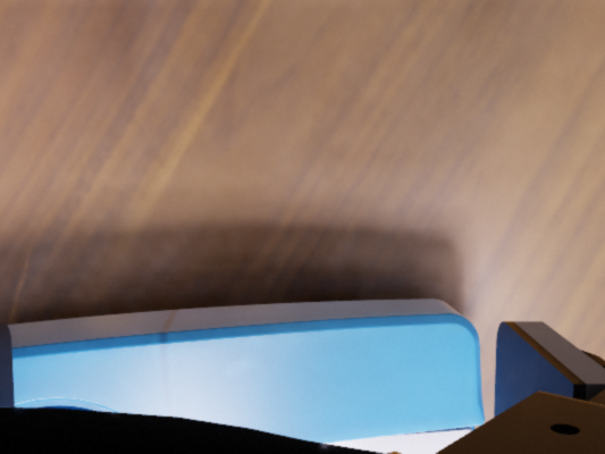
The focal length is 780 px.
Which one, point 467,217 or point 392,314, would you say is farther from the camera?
point 467,217

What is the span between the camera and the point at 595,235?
24.7cm

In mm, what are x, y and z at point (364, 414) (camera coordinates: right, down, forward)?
(17, 51, 211)

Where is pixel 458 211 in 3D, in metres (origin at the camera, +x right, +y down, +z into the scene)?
(0.049, -0.005, 0.246)

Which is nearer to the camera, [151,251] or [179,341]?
[179,341]

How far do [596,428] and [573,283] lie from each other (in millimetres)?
190

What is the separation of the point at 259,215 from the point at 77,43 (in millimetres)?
77

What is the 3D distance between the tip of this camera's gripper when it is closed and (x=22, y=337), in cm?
9.5

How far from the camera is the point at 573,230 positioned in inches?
9.72

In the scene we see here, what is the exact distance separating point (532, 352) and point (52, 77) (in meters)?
0.179

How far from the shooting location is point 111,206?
0.243 m

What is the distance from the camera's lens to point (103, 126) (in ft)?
0.791

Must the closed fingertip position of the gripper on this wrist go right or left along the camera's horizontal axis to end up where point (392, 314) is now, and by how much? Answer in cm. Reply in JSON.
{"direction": "right", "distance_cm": 3.3}

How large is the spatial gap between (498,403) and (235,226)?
0.415ft

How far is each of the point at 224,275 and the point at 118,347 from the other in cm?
5.4

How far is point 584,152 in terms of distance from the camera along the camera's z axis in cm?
24.5

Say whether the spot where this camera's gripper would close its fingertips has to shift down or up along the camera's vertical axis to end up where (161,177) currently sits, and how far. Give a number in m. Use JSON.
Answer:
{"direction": "up", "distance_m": 0.041}

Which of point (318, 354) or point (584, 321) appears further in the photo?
point (584, 321)

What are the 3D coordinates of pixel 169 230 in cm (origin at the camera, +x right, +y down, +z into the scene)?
(-4.2, 0.1, 24.4)

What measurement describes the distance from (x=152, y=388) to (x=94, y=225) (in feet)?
0.216

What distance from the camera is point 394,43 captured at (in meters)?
0.240

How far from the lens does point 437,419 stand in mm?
214

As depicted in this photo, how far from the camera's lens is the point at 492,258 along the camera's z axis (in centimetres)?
24.7

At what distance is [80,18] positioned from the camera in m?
0.238

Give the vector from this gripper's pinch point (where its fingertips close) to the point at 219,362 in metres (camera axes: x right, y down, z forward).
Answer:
(-0.013, 0.010, 0.060)
